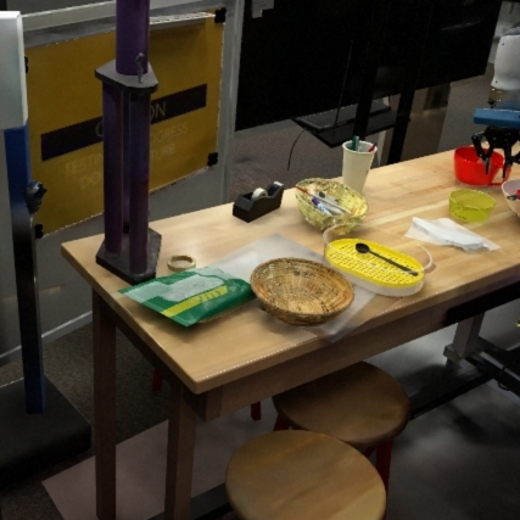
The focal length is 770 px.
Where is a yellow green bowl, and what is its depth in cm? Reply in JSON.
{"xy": [464, 210], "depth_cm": 200.2}
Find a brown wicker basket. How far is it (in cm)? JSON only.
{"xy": [307, 273], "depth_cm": 168.8}
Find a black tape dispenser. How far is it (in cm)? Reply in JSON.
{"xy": [260, 199], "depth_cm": 196.2}
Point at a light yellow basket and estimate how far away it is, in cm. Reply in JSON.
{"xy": [308, 210], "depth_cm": 193.5}
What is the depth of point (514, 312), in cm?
338.0
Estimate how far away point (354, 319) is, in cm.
160.6
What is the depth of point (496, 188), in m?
2.221
